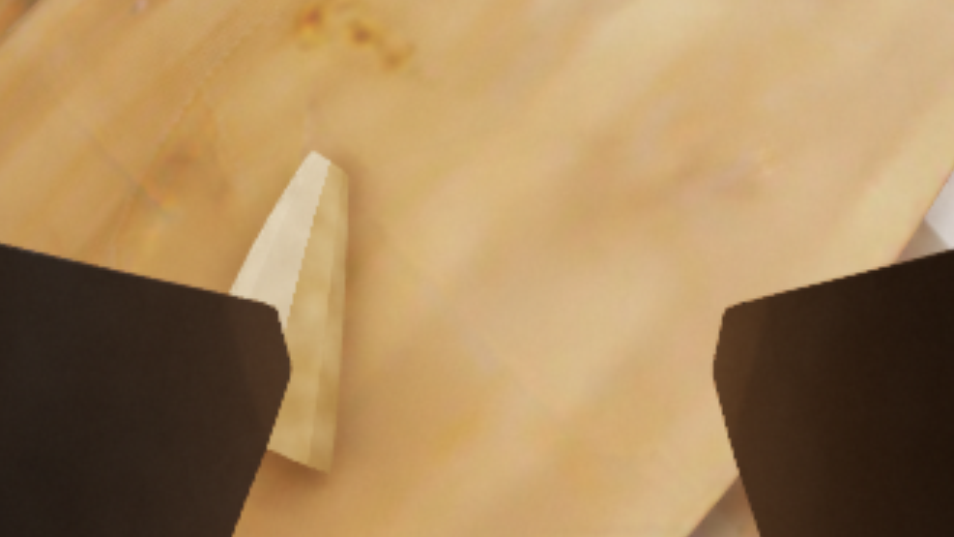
For alignment with the spot at column 711, row 419, what lateral step should the arm take?
Right: 4.5 centimeters

Are the gripper fingertips closer than 5 centimeters to the spot at column 540, row 13?
No

Ignoring left-right and up-down, how far ahead of the fingers along the approach axis is the spot at column 711, row 419?
Approximately 4.0 centimeters

